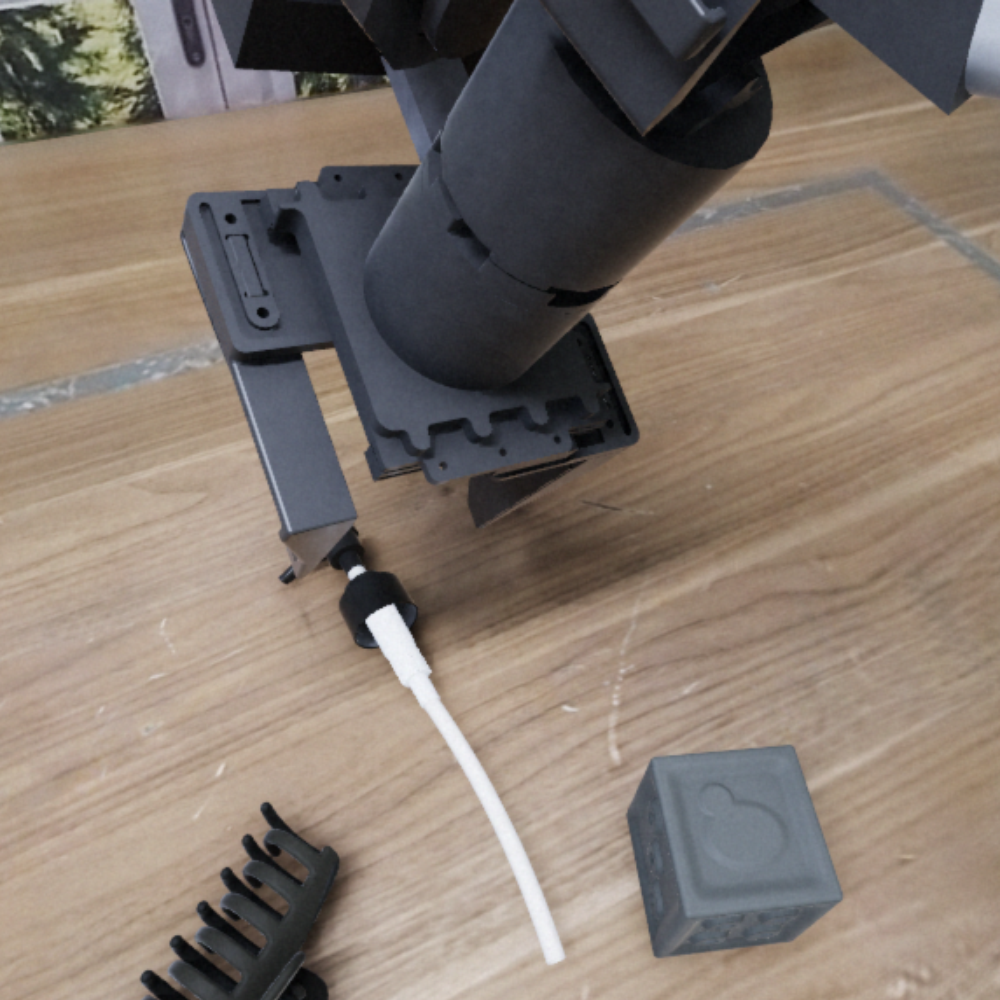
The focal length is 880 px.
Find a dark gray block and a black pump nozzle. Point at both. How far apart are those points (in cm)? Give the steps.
Dark gray block: pixel (759, 827), depth: about 30.3 cm
Black pump nozzle: pixel (385, 607), depth: about 38.1 cm
Offset across the image: about 15.6 cm
Depth offset = 38.1 - 30.3 = 7.8 cm
Distance = sqrt(offset across the image^2 + depth offset^2) = sqrt(15.6^2 + 7.8^2) = 17.4 cm
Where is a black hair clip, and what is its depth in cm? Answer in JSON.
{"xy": [266, 969], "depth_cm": 28.4}
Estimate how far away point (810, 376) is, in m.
0.540
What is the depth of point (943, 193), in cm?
69.7
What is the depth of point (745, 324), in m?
0.567
